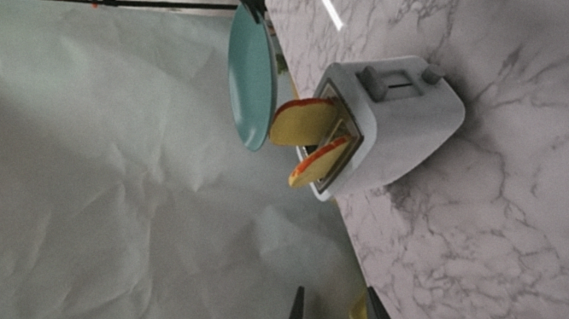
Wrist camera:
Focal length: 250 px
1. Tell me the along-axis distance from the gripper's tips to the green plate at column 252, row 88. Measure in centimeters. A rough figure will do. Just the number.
24
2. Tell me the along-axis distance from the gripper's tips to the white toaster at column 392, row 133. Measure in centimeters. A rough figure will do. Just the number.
17
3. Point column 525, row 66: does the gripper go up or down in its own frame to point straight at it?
up
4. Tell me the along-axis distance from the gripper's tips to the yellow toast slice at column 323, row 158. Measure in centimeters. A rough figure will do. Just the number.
19
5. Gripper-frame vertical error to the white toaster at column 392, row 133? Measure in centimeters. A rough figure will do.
up: 6
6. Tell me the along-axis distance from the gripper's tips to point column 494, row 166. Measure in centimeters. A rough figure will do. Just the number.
21
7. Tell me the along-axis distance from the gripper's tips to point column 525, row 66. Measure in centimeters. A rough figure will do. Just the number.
18
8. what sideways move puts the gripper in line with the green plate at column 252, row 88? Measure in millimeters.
left: 93
